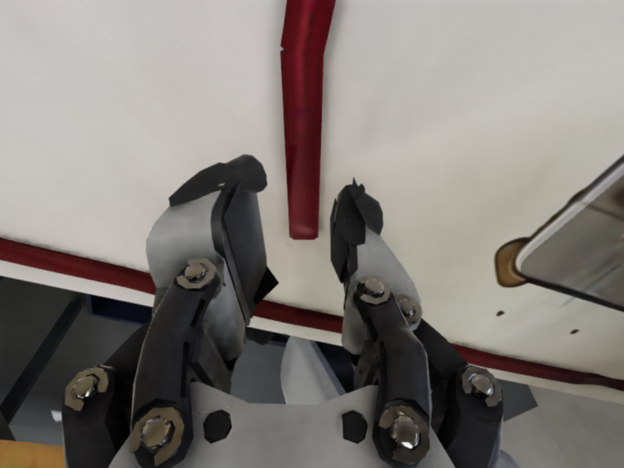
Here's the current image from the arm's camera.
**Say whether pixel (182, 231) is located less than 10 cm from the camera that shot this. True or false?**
True.

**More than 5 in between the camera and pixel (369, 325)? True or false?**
False.

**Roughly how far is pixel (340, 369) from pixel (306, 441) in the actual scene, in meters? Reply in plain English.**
A string stretched from pixel (340, 369) to pixel (306, 441) would measure 0.634 m.

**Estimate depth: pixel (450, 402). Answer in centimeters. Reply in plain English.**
The z-distance from the camera to pixel (450, 402) is 7.5 cm.

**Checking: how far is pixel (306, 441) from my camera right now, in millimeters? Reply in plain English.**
In camera coordinates, pixel (306, 441) has a depth of 61 mm.

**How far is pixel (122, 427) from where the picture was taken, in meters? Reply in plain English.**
Measured from the camera, pixel (122, 427) is 0.070 m away.

